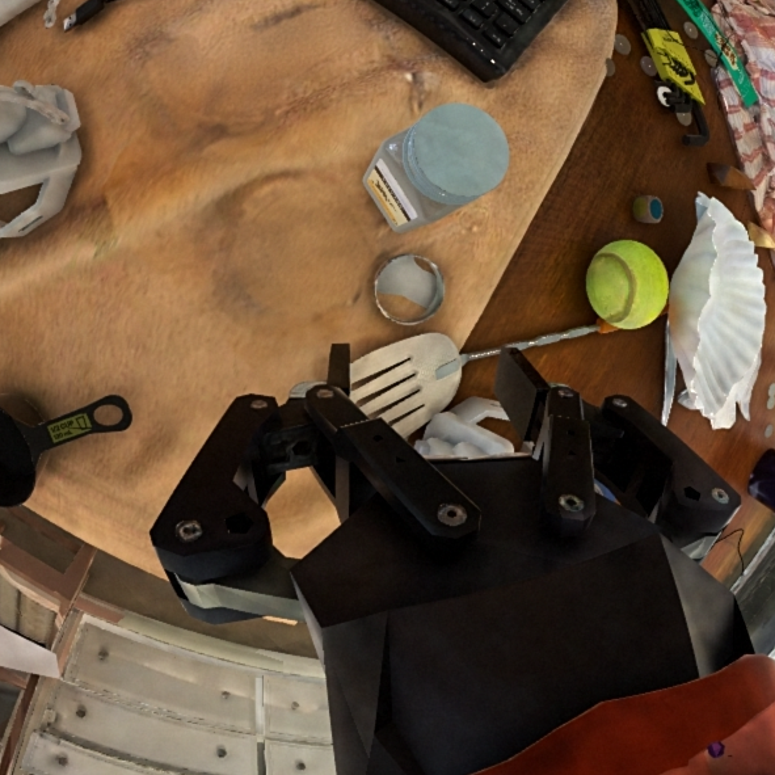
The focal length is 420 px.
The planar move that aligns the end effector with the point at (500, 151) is 3 centimetres right and 9 centimetres up.
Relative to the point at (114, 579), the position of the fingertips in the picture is higher.
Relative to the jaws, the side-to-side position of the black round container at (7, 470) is 30 centimetres left.
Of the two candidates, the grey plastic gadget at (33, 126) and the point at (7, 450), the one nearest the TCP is the grey plastic gadget at (33, 126).
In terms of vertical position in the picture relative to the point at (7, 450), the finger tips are further up.
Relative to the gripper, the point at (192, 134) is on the left.
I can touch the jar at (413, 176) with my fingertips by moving 0 centimetres left, 7 centimetres up and 2 centimetres forward.
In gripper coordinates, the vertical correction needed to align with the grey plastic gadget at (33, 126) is 12 centimetres up.
